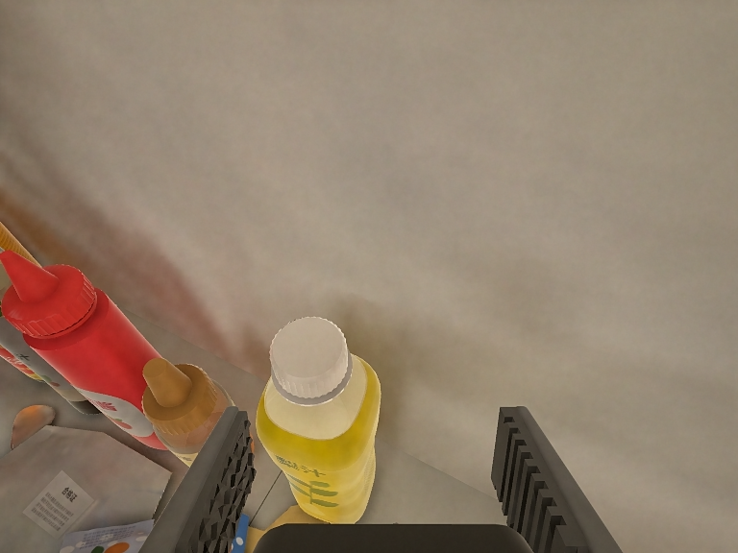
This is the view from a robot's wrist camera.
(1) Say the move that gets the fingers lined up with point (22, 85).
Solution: Left by 18.2cm / up by 10.1cm.
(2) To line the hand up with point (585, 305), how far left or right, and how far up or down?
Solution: Right by 7.4cm / up by 2.2cm.
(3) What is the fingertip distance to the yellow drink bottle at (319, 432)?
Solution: 7.0cm.
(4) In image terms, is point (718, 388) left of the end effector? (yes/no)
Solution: No.
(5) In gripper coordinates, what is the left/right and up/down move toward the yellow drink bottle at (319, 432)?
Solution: Left by 2.3cm / down by 4.1cm.
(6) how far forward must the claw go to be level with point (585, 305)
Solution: 4.2cm.
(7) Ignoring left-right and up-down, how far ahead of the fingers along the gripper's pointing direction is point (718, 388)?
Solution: 3.1cm.
